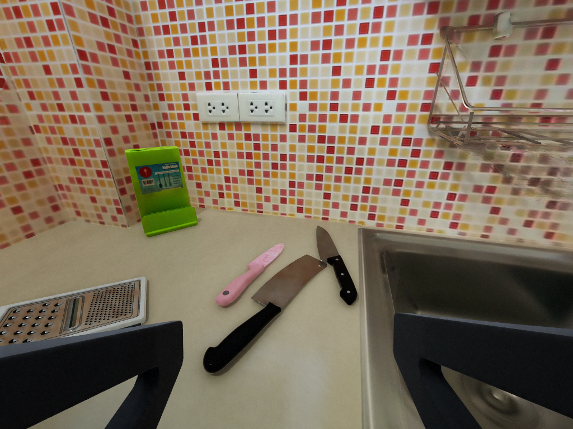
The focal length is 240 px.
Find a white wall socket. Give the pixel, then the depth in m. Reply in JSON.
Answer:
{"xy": [272, 106], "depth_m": 0.598}

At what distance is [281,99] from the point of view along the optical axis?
58.6cm

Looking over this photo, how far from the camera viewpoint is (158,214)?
62.6cm

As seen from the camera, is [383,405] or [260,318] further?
[260,318]

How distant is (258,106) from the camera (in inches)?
23.85

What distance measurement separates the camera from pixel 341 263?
488 mm

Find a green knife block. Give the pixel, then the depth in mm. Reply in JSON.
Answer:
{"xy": [156, 165], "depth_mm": 612}

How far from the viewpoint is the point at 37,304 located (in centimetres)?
38.0

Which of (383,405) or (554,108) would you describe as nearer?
(383,405)

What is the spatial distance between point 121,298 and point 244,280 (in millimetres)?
203

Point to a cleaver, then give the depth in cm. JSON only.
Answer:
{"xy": [236, 341], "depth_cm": 32.1}

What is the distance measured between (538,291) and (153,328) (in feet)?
2.57

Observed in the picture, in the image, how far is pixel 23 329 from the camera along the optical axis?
339mm

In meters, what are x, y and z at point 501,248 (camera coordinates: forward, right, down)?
(0.561, 0.500, 0.079)

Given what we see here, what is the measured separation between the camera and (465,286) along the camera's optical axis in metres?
0.58

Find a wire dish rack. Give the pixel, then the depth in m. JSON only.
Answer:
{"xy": [505, 25], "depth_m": 0.435}

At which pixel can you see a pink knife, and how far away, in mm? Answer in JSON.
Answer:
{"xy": [271, 254], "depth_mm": 534}

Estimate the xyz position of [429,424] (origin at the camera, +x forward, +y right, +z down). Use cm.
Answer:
(5.8, 3.4, 5.1)

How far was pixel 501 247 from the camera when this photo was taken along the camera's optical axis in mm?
565

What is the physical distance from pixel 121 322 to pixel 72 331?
59 mm
